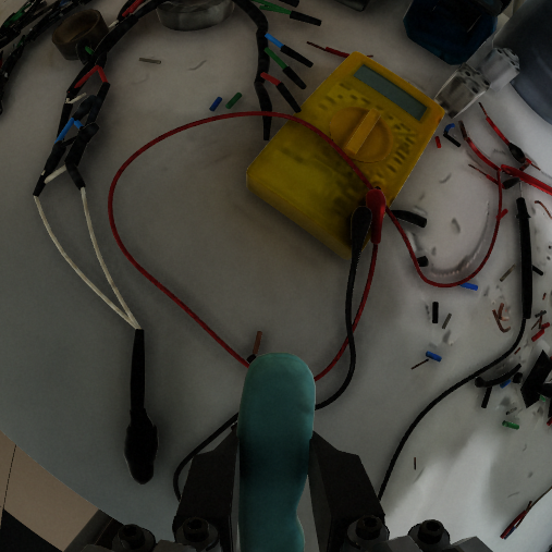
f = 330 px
Q: Is the yellow multimeter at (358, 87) less than 27 centimeters from where the fingers end? Answer yes or no.
A: Yes
Q: How far must the arm move sideways so the gripper is aligned with the black taped cable at (140, 426)?
A: Left 7.2 centimeters
Q: Question for the scene: gripper goes 8 centimeters ahead in its facing direction — is the black taped cable at (140, 426) still beyond it? Answer yes or no.
A: No
